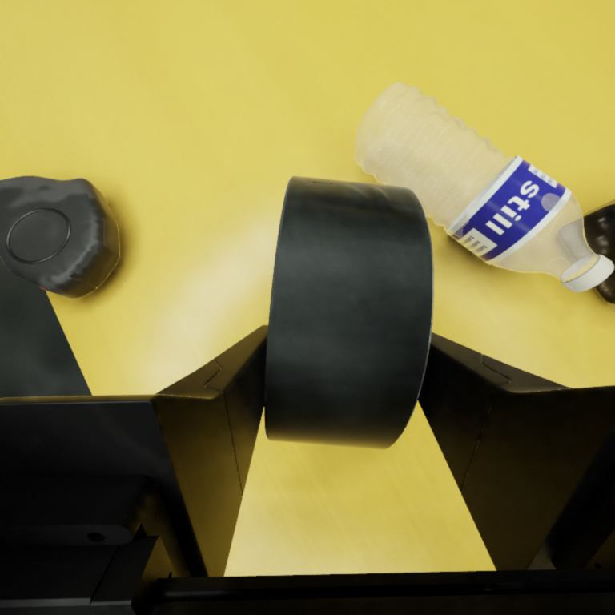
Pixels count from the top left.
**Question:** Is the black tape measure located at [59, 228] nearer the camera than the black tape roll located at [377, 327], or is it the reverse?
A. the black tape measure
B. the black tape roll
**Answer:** B

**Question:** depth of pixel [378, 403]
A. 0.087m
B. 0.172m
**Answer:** A

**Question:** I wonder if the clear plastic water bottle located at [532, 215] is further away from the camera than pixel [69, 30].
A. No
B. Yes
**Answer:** A

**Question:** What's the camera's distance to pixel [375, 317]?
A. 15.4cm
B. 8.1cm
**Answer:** B

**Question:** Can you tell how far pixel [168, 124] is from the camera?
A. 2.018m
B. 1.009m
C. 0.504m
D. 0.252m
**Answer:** D

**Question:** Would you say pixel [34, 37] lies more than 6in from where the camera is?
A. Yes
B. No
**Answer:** A

